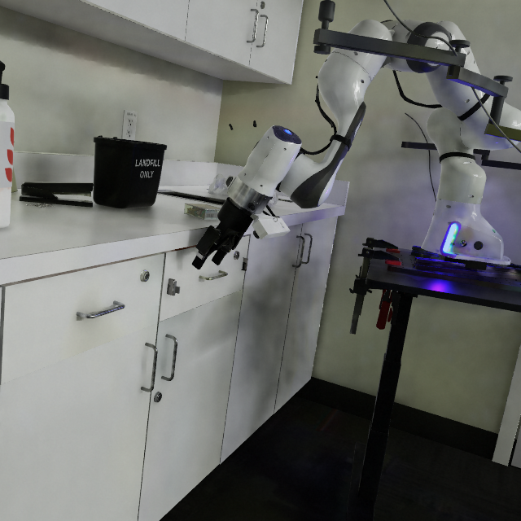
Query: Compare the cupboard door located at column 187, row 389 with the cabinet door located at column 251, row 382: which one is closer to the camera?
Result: cupboard door
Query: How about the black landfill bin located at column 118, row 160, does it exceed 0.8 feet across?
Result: nope
